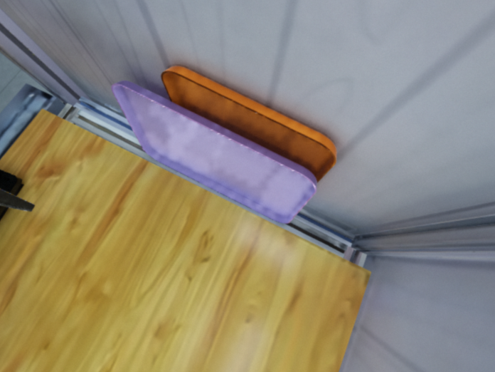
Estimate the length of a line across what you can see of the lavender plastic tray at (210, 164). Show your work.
True span: about 30.7 cm
Opposite edges: (122, 110), (307, 202)
Span in the image = sqrt((307 - 122)^2 + (202 - 110)^2) = 207 px
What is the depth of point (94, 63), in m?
0.42
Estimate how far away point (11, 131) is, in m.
0.51
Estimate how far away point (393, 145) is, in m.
0.26
